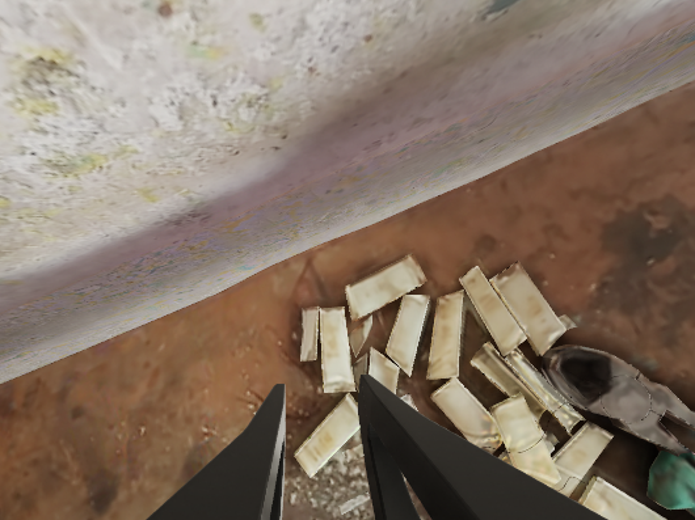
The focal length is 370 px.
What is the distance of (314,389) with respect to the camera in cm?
18.5

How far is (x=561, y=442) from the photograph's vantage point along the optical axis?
7.33 inches

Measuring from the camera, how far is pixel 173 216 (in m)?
0.24

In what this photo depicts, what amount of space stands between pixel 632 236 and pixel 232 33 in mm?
202

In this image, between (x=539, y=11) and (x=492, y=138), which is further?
(x=492, y=138)

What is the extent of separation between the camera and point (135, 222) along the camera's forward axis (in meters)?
0.23

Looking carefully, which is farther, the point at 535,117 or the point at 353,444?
the point at 535,117

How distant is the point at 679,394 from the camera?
0.629 feet

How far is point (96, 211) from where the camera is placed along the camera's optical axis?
196 mm

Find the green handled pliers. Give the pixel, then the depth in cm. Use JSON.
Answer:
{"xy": [675, 474], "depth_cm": 17.3}

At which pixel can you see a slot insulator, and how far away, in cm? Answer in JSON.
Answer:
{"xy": [331, 338], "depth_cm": 18.6}

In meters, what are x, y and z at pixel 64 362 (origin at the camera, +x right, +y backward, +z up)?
(-0.156, -0.182, -0.057)

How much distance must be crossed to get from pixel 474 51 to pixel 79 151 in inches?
8.05

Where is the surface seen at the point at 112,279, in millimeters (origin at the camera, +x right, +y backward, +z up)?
(-217, -310, -18)

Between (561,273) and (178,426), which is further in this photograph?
(561,273)

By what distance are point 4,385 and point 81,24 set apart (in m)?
0.20

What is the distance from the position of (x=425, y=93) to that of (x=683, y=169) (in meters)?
0.13

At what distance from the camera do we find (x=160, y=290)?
40.7 centimetres

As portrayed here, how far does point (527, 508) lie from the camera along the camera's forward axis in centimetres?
5.4
